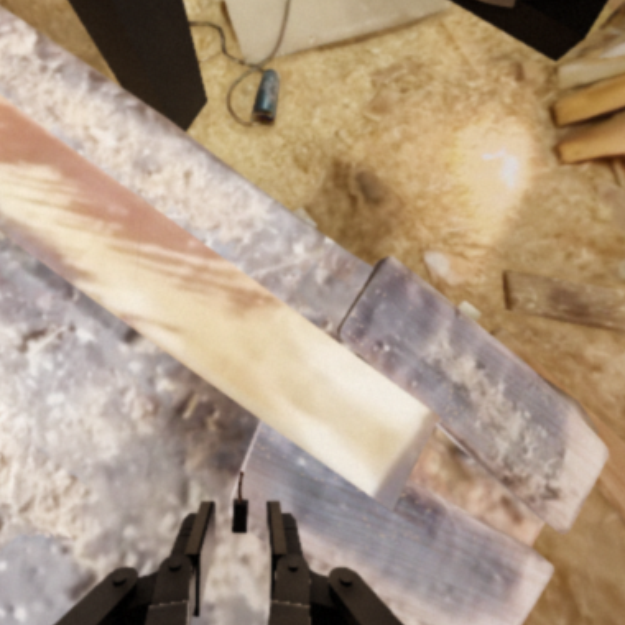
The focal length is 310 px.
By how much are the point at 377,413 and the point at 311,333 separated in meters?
0.040

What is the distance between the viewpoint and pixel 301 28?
744 mm

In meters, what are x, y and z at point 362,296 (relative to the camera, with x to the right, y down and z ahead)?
(0.023, -0.015, 0.199)

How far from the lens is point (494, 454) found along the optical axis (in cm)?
21.6

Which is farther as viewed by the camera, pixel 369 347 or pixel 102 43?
pixel 102 43

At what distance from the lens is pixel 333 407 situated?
131mm

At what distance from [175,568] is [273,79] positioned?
920 mm

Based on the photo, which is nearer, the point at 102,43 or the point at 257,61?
the point at 102,43

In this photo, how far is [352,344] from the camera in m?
0.198

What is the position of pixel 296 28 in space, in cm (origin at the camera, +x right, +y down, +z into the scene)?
(-5.9, -79.1, 74.1)

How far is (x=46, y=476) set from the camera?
0.173 m

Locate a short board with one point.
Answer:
[540, 303]

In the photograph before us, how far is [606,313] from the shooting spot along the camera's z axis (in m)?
0.705

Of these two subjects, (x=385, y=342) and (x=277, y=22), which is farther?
(x=277, y=22)

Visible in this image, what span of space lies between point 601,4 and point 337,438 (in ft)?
1.048

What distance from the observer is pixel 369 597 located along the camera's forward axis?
126 mm

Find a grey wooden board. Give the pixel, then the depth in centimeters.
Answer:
(438,364), 21.0 centimeters

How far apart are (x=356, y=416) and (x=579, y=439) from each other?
165 mm

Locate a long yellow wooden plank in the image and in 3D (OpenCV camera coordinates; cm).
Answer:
(165,285), at (-6.3, -1.3, 11.5)

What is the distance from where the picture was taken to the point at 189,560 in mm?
128
